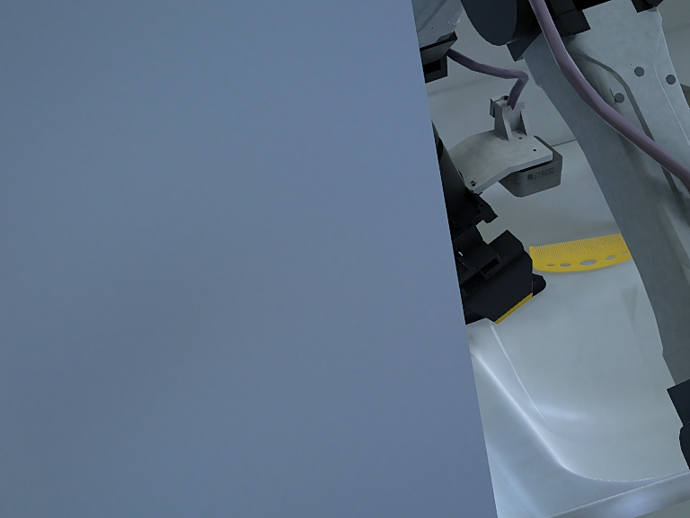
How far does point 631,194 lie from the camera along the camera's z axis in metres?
0.841

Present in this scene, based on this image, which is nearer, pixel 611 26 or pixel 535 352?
pixel 611 26

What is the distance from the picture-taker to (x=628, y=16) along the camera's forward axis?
84.8cm

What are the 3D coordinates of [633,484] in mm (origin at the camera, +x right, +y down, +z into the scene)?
(184, 143, 1043)

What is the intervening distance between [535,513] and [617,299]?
32.1 cm

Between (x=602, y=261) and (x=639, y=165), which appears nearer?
(x=639, y=165)

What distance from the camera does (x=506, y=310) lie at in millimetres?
1205

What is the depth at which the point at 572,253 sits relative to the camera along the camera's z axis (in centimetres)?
134.0

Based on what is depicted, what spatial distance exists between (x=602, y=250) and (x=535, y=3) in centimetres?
55.2

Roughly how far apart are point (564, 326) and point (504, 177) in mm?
149

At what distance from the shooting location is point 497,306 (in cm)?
119.7

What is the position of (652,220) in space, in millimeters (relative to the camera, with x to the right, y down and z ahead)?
(156, -19, 831)

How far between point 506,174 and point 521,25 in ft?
1.164

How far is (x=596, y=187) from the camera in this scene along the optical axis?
4.537ft

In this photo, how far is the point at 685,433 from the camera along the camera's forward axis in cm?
82.7

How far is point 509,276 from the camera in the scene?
118.6cm

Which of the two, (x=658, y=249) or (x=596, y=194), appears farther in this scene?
(x=596, y=194)
